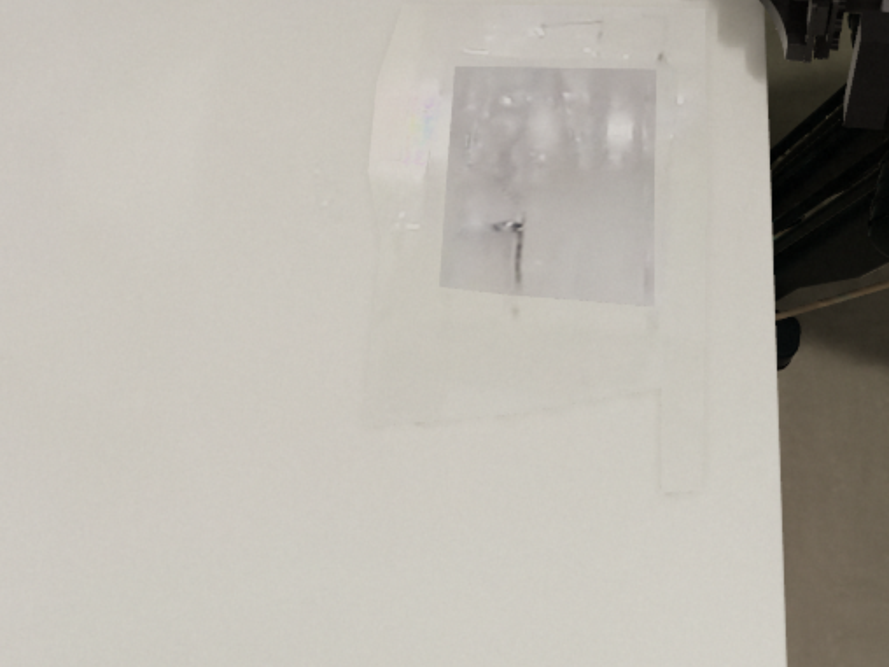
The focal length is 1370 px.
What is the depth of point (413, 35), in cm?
102.7
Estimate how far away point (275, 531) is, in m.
0.880
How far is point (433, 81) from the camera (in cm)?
101.0
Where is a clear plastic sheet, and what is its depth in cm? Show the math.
Position in the image: (564, 286)
Opposite edges: (381, 244), (704, 251)
Apparent size = √((704 − 381)² + (251 − 244)²) = 323 px
Physical size ≈ 22.3 cm
Distance = focal length × physical size ÷ apparent size = 1370 × 22.3 ÷ 323 = 94.6 cm
